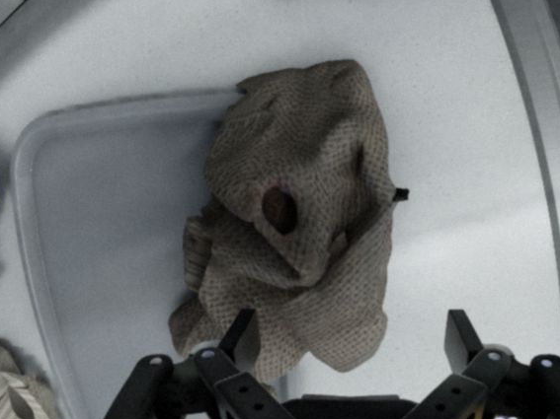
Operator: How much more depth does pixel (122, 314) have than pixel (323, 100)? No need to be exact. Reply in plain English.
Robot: 4 inches behind.
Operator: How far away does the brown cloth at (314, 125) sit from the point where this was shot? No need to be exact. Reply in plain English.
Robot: Somewhere near 10 inches.
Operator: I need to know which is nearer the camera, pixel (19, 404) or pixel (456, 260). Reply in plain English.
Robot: Closer: pixel (456, 260)
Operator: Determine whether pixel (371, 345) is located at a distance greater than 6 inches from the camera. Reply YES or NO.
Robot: YES
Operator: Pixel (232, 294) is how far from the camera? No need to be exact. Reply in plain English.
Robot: About 10 inches.
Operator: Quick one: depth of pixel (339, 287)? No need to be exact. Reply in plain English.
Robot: Somewhere near 9 inches.
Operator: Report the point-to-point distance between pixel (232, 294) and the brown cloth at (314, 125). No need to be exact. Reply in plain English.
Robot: About 5 inches apart.
